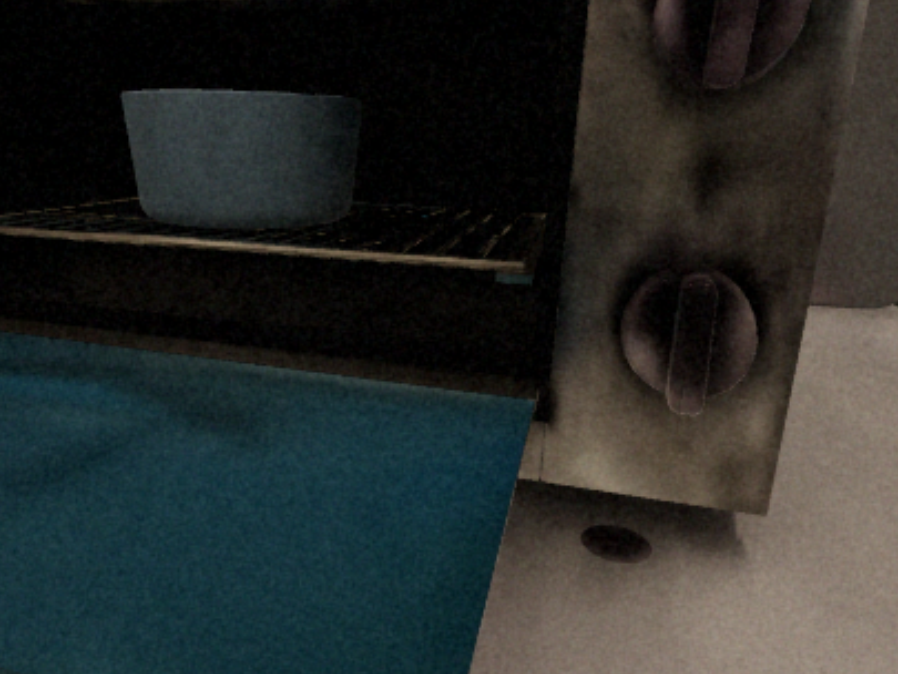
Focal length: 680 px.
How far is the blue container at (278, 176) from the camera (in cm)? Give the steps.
True size ≈ 9.8 cm
Edges: (133, 159), (356, 159)
Apparent size = 356 - 133 = 223 px
Depth = focal length * true size / apparent size = 680 * 9.8 / 223 = 29.9 cm
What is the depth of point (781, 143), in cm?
17.3
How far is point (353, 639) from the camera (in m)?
0.08
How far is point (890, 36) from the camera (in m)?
0.45
